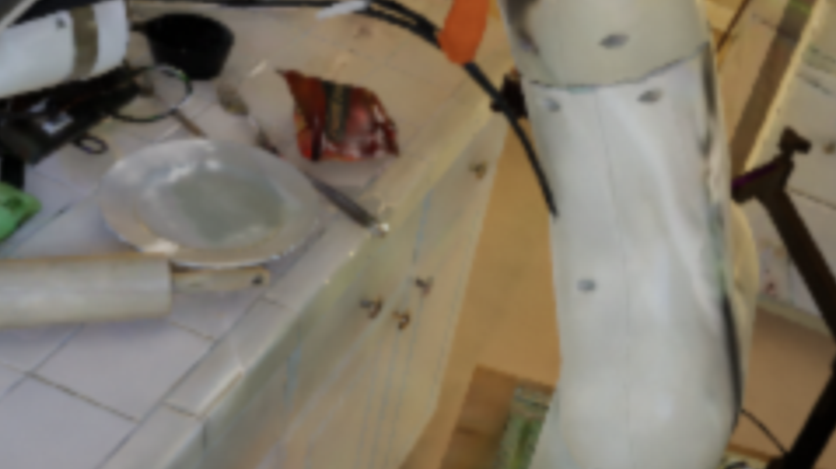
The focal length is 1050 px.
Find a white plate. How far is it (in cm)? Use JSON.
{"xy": [229, 208], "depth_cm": 107.6}
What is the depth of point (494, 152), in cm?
161.5
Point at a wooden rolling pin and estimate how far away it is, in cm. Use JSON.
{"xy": [64, 288], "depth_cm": 87.9}
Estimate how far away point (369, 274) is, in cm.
121.0
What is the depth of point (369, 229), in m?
1.116
